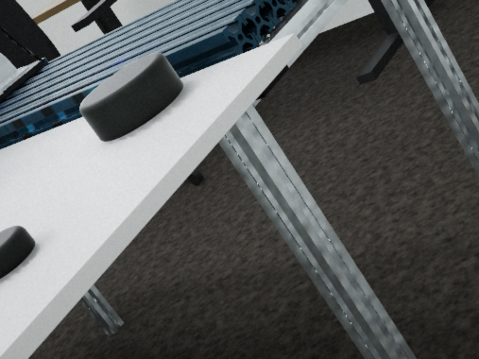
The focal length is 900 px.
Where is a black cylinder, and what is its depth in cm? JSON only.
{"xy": [131, 108], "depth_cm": 104.5}
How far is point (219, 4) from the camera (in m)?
1.256
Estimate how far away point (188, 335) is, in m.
2.267
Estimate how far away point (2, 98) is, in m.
1.647
